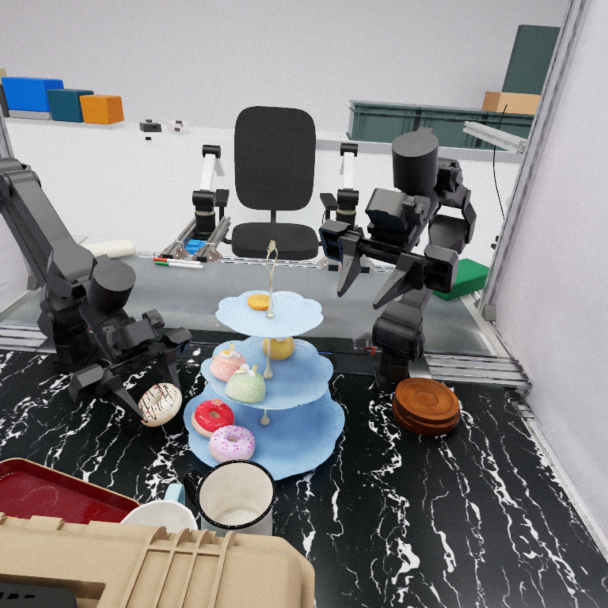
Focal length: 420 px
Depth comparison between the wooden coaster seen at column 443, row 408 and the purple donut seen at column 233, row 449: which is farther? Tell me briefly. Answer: The wooden coaster.
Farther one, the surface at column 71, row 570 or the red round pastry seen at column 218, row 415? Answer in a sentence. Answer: That would be the red round pastry seen at column 218, row 415.
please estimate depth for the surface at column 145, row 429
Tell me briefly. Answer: About 677 mm.
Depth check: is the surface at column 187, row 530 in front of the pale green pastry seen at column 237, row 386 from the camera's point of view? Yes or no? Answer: yes
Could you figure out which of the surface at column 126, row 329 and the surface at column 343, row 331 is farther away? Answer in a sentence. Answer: The surface at column 343, row 331, it's more distant.
